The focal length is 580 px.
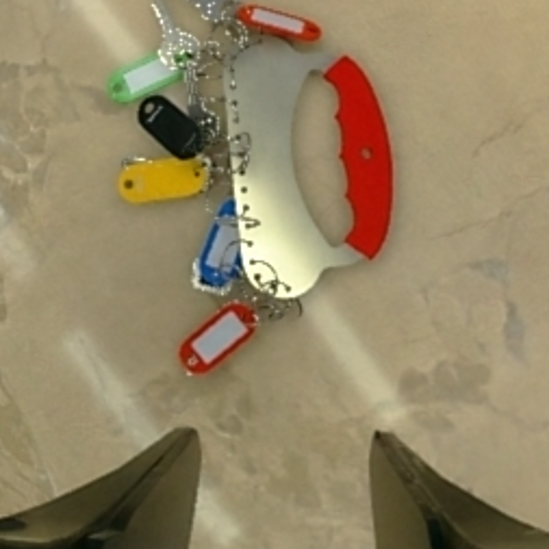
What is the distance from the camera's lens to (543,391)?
32.5 centimetres

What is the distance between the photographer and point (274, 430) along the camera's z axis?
31.8cm

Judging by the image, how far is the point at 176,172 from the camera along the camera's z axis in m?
0.309

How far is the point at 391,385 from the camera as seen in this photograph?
12.65 inches

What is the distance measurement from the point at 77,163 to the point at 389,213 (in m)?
0.178

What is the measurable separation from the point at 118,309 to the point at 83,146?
0.096 metres

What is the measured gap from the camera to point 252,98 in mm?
310

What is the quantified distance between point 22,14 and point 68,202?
12.8cm

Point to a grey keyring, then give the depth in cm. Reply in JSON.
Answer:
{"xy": [274, 228], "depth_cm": 31.1}

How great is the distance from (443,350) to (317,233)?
0.100 meters

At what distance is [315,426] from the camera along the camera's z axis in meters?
0.319

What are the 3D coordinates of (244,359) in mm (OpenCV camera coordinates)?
(-17, 47, 318)

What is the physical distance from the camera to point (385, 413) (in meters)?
0.321

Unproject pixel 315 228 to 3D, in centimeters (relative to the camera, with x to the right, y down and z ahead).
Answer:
(2.2, -2.5, 31.3)

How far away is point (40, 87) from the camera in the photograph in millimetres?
312
